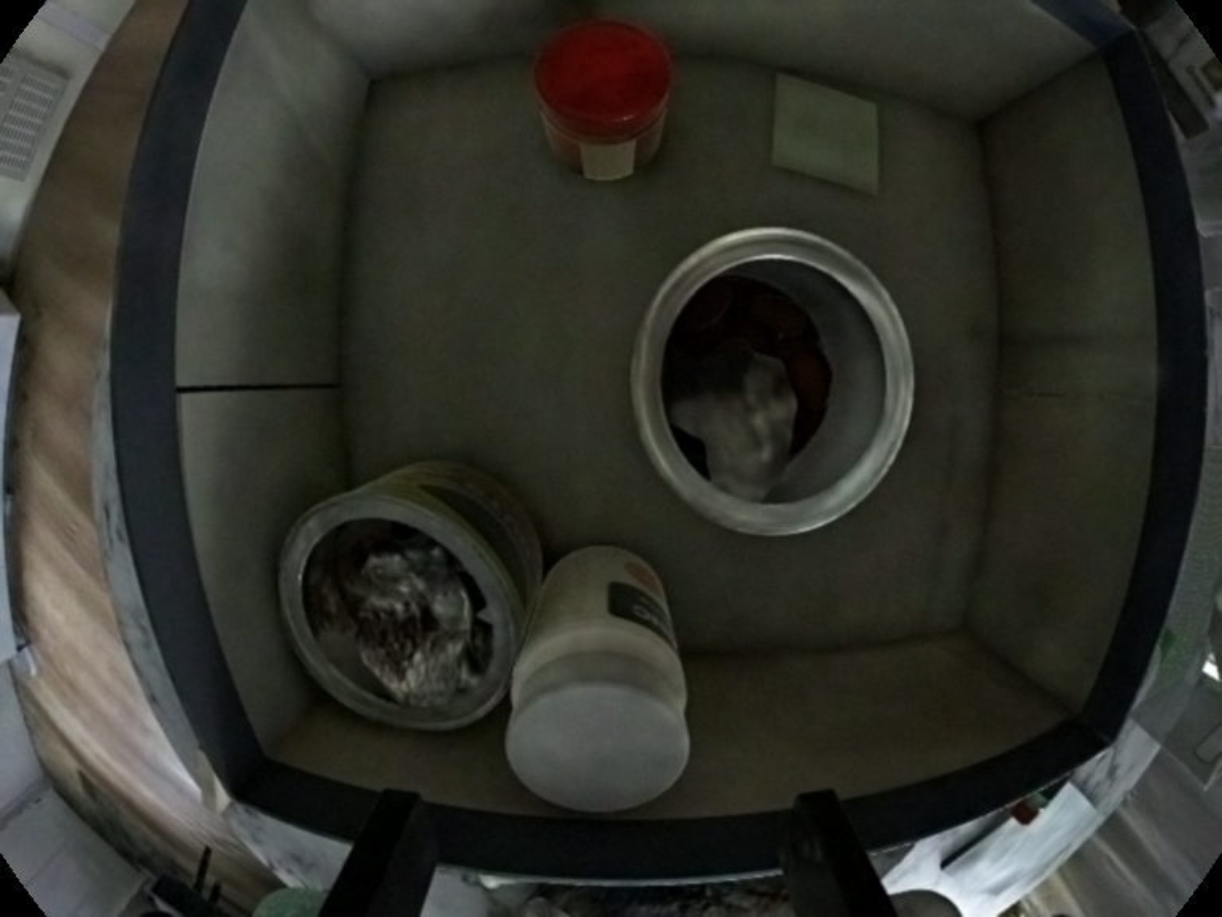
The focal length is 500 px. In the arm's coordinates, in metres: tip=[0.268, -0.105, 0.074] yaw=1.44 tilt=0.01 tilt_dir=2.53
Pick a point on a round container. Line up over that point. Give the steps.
Round container: pixel (401, 642)
Going straight down, the gripper lands at: (608, 728)
Gap right in the picture ≈ -0.074 m
Gap up in the picture ≈ -0.008 m (measured parallel to the ground, though from here the point appears above the landing spot)
Picture right, in the arm's axes = (cos(yaw), sin(yaw)) = (cos(1.44), sin(1.44)) = (0.130, 0.991)
Picture up, in the arm's axes = (-sin(yaw), cos(yaw)) = (-0.991, 0.130)
Move = gap right × picture right + gap up × picture up = -0.074 × (0.130, 0.991) + (-0.008) × (-0.991, 0.130) = (-0.002, -0.074) m
New position = tip + move = (0.268, -0.105) + (-0.002, -0.074) = (0.266, -0.179) m
Distance to move = √((-0.002)² + (-0.074)²) = 0.074 m
Lined up to begin with (within 0.02 m)? 0.074 ≥ 0.02, so no
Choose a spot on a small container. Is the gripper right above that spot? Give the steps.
Small container: pixel (616, 166)
Going straight down, the gripper lands at: (608, 728)
Gap right in the picture ≈ 0.002 m
Gap up in the picture ≈ 0.163 m
Picture right, in the arm's axes = (cos(yaw), sin(yaw)) = (cos(1.44), sin(1.44)) = (0.130, 0.991)
Picture up, in the arm's axes = (-sin(yaw), cos(yaw)) = (-0.991, 0.130)
Move = gap right × picture right + gap up × picture up = 0.002 × (0.130, 0.991) + 0.163 × (-0.991, 0.130) = (-0.161, 0.023) m
New position = tip + move = (0.268, -0.105) + (-0.161, 0.023) = (0.107, -0.082) m
Distance to move = √((-0.161)² + 0.023²) = 0.163 m
Lined up (within 0.02 m)? 0.163 ≥ 0.02, so no
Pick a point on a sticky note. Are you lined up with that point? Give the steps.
Sticky note: pixel (848, 156)
Going straight down, the gripper lands at: (608, 728)
Gap right in the picture ≈ 0.103 m
Gap up in the picture ≈ 0.184 m
Picture right, in the arm's axes = (cos(yaw), sin(yaw)) = (cos(1.44), sin(1.44)) = (0.130, 0.991)
Picture up, in the arm's axes = (-sin(yaw), cos(yaw)) = (-0.991, 0.130)
Move = gap right × picture right + gap up × picture up = 0.103 × (0.130, 0.991) + 0.184 × (-0.991, 0.130) = (-0.169, 0.126) m
New position = tip + move = (0.268, -0.105) + (-0.169, 0.126) = (0.099, 0.021) m
Distance to move = √((-0.169)² + 0.126²) = 0.211 m
Lined up (within 0.02 m)? 0.211 ≥ 0.02, so no
